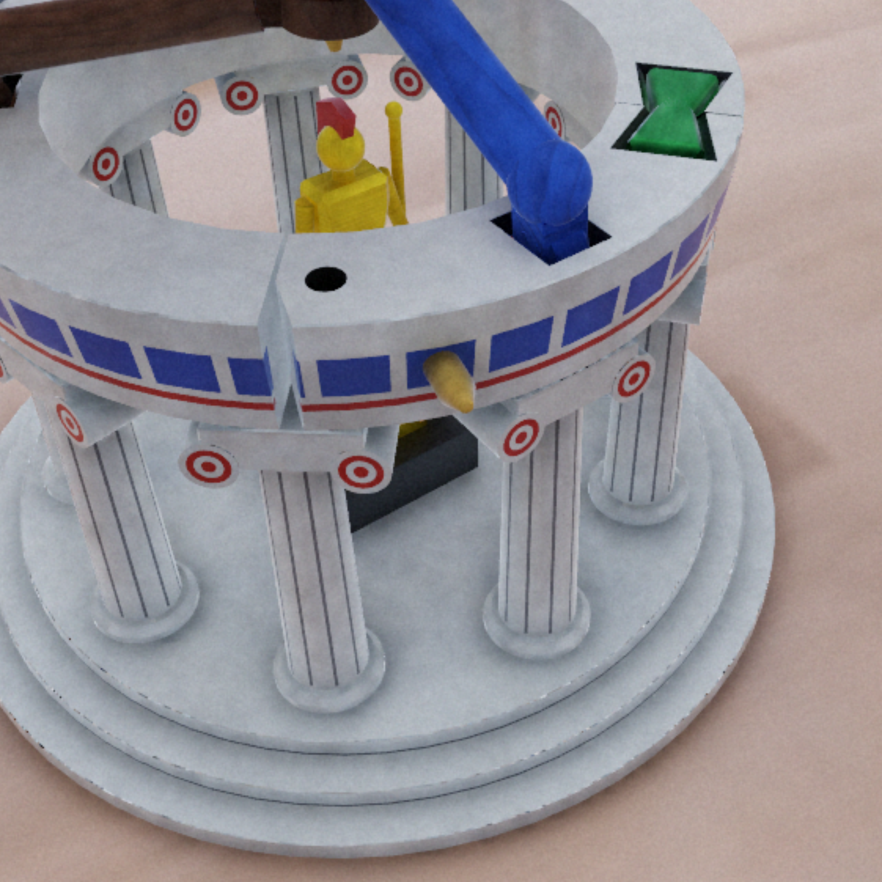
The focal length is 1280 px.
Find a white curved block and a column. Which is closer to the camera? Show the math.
White curved block: pixel (343, 323), depth ≈ 22.1 cm
Column: pixel (533, 519), depth ≈ 28.6 cm
Comparison: 22.1 < 28.6
Answer: white curved block
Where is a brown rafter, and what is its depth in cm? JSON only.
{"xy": [202, 2], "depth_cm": 26.7}
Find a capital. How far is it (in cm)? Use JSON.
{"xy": [629, 378], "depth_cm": 26.7}
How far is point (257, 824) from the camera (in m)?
0.297
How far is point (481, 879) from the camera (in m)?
0.295
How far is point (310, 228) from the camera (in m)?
0.306
